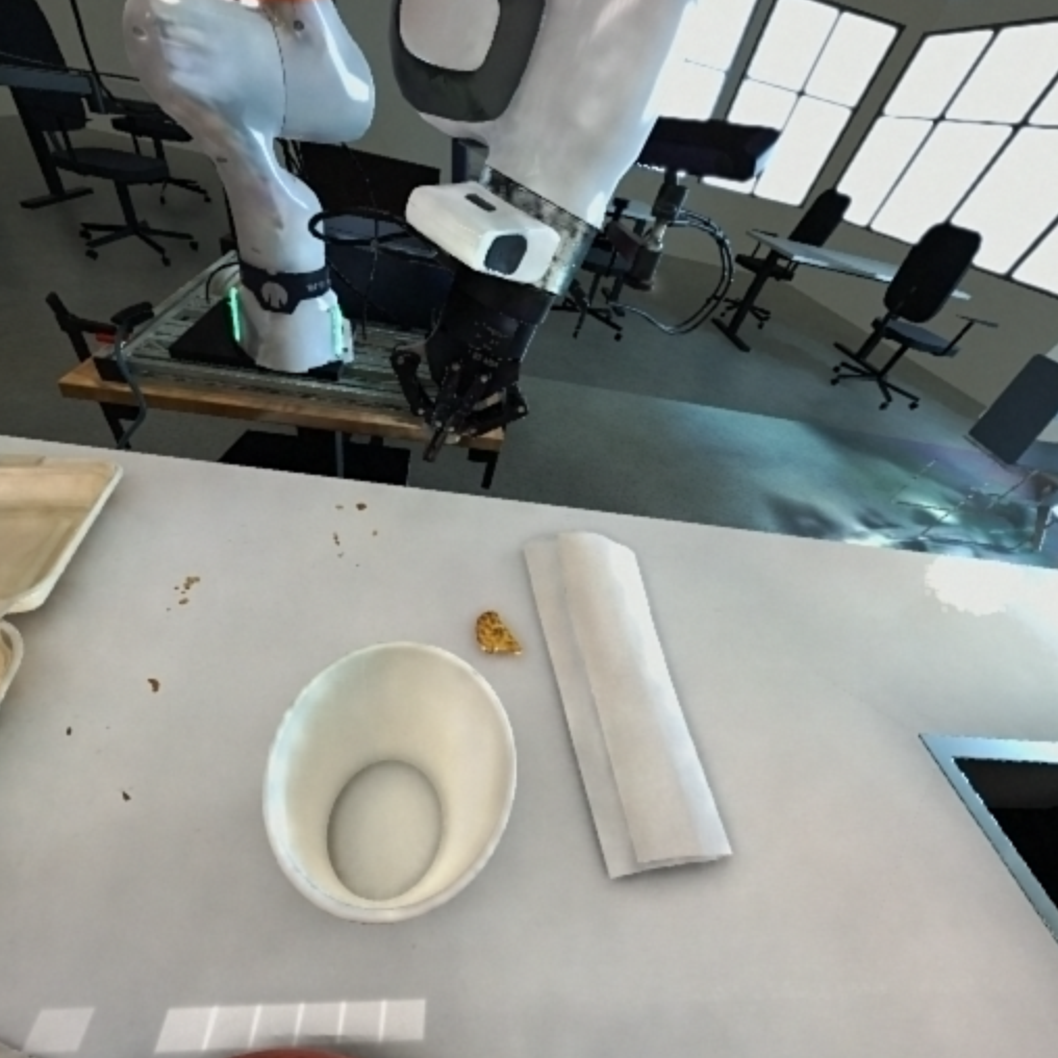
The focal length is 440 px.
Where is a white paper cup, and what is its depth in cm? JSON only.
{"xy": [400, 825], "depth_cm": 23.2}
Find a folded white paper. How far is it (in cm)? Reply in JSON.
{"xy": [615, 665], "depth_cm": 31.4}
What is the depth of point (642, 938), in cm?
22.5
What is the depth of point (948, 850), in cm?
28.3
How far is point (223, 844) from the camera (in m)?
0.221
